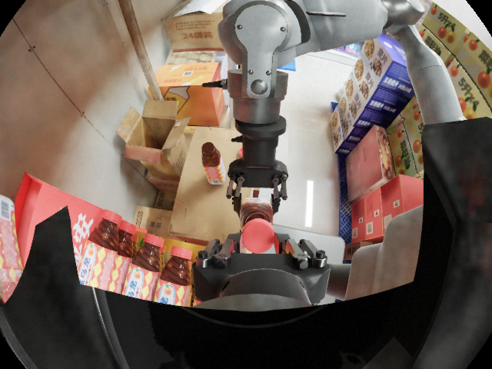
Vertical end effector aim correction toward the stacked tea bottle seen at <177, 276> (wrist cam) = Down.
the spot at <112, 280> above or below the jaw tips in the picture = Below.
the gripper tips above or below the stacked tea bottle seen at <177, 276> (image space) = Above.
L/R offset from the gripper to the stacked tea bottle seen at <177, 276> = Left 132 millimetres.
